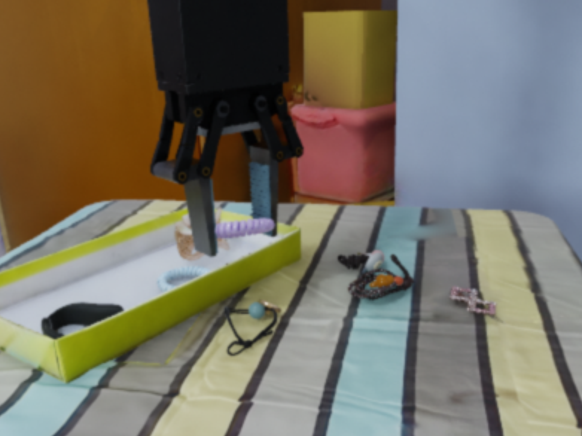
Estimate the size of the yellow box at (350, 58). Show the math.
Physical span ≈ 19.3 cm
Opposite edges: (350, 10), (350, 108)
Span in the image = 108 − 10 = 98 px
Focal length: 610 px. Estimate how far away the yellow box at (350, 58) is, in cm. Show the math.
Depth = focal length × physical span / span in the image = 610 × 19.3 / 98 = 120.1 cm
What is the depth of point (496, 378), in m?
0.423
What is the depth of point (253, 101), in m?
0.453
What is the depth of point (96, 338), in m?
0.441
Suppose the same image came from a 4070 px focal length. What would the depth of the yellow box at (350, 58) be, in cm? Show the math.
Depth = focal length × physical span / span in the image = 4070 × 19.3 / 98 = 801.5 cm
